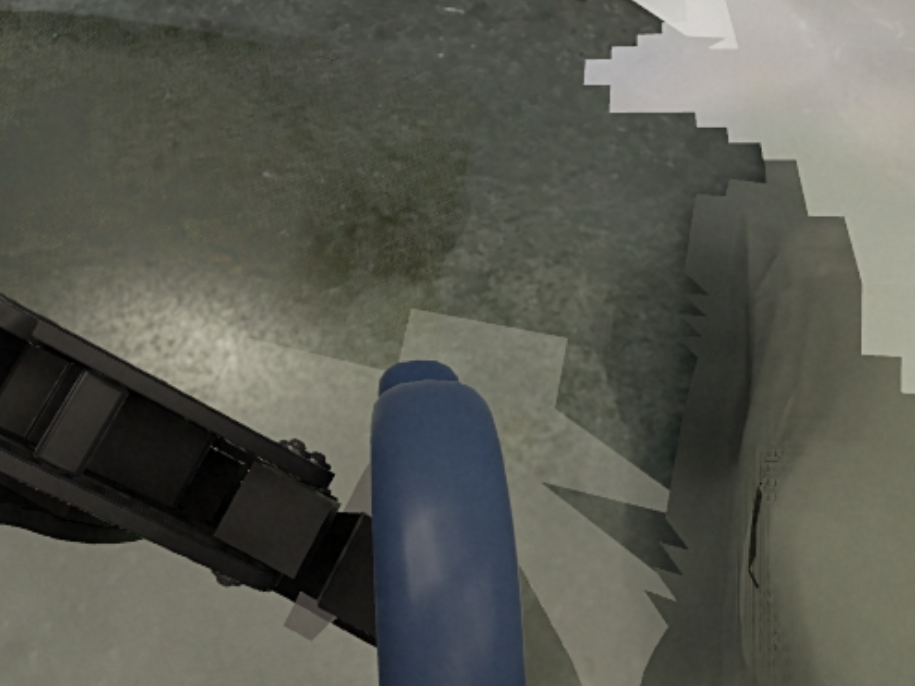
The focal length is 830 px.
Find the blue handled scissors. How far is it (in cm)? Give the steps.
Pixel: (435, 555)
Edge pixels: (377, 667), (524, 660)
Apparent size = √((524 - 377)² + (667 - 660)²) = 147 px
Actual size ≈ 1.3 cm
Depth = focal length × actual size / apparent size = 830 × 1.3 / 147 = 7.3 cm
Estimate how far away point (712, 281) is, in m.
0.336
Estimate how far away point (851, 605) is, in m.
0.226
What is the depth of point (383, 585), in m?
0.072
